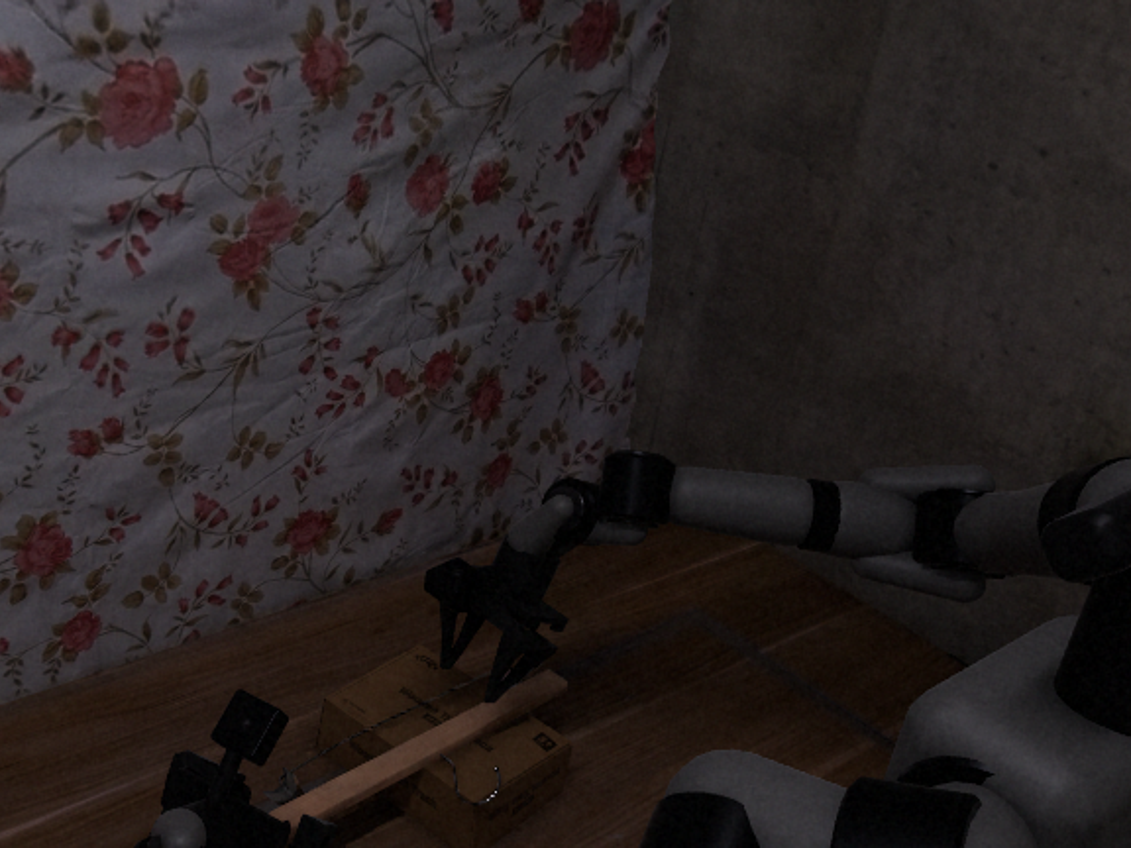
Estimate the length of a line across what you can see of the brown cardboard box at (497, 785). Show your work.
Real size: about 16.7 cm
Opposite edges: (422, 825), (573, 745)
Size in pixels = sqrt((573 - 422)^2 + (825 - 745)^2) = 171 px
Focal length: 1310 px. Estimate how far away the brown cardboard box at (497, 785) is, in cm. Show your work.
Depth = focal length * real size / size in pixels = 1310 * 16.7 / 171 = 127.9 cm
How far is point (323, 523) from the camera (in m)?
1.54
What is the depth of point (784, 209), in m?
1.69
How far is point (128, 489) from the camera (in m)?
1.34
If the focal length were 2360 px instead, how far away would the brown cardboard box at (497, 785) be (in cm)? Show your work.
Depth = focal length * real size / size in pixels = 2360 * 16.7 / 171 = 230.5 cm
